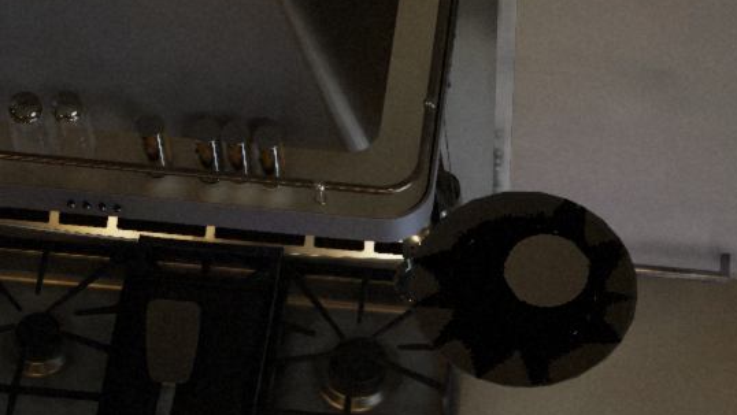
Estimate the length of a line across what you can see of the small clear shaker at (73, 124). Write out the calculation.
Actual size: about 4.5 cm
Opposite edges: (50, 130), (90, 121)
Size in the image = sqrt((90 - 50)^2 + (130 - 121)^2) = 41 px
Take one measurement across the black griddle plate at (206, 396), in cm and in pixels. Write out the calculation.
Actual size: about 22.0 cm
Opposite edges: (107, 376), (256, 403)
Size in the image = sqrt((256 - 107)^2 + (403 - 376)^2) = 151 px
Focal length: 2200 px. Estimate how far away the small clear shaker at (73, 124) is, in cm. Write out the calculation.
Depth = focal length * actual size / size in the image = 2200 * 4.5 / 41 = 241.5 cm
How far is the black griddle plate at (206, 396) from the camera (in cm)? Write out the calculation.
Depth = focal length * actual size / size in the image = 2200 * 22.0 / 151 = 320.5 cm
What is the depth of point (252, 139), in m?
2.488
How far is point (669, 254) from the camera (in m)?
2.732
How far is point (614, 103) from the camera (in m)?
2.479
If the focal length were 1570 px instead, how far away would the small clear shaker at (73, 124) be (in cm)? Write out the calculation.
Depth = focal length * actual size / size in the image = 1570 * 4.5 / 41 = 172.3 cm
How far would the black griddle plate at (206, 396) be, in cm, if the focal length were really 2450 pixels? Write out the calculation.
Depth = focal length * actual size / size in the image = 2450 * 22.0 / 151 = 357.0 cm
